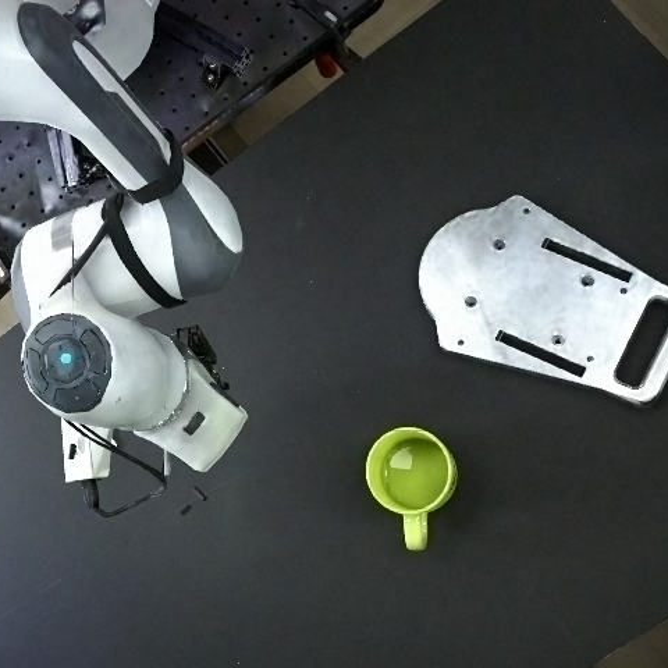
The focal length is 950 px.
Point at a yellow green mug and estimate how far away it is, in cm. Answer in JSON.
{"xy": [408, 466], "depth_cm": 102.9}
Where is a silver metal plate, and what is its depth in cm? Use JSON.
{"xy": [542, 302], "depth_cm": 101.3}
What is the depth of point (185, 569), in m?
1.085
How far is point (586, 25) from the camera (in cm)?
107.5
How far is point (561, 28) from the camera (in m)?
1.082
